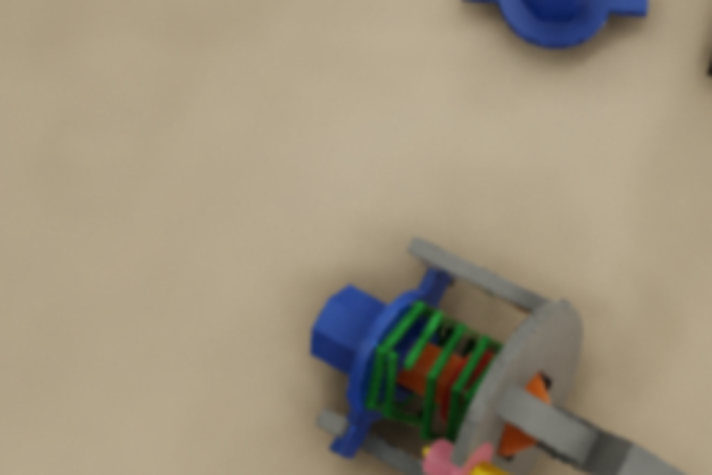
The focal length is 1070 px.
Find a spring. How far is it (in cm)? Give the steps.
Pixel: (410, 361)
Edges: (402, 422), (454, 319)
Apparent size = sqrt((454 - 402)^2 + (422 - 319)^2) = 115 px
Real size: about 3.2 cm
Depth = focal length * real size / apparent size = 1070 * 3.2 / 115 = 29.8 cm
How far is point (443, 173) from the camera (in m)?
0.34
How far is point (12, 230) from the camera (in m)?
0.33
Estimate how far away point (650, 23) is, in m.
0.36
